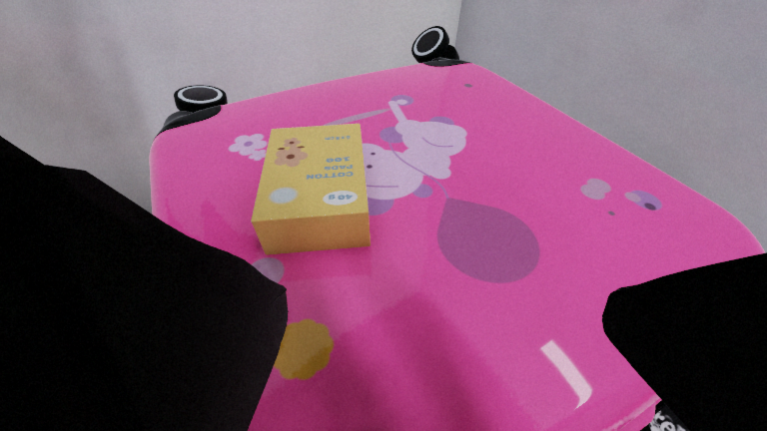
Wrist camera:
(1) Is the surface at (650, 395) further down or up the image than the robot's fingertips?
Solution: down
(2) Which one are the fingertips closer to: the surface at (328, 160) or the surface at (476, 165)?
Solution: surface at (328, 160)
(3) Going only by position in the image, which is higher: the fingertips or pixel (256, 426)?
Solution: the fingertips
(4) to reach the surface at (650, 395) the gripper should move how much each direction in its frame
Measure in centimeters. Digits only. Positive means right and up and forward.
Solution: [11.8, -10.0, 4.4]
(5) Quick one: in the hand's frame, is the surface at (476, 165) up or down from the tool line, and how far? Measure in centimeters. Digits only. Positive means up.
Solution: -2.0
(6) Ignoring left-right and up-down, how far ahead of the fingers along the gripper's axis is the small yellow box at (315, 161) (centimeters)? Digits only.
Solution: 14.2
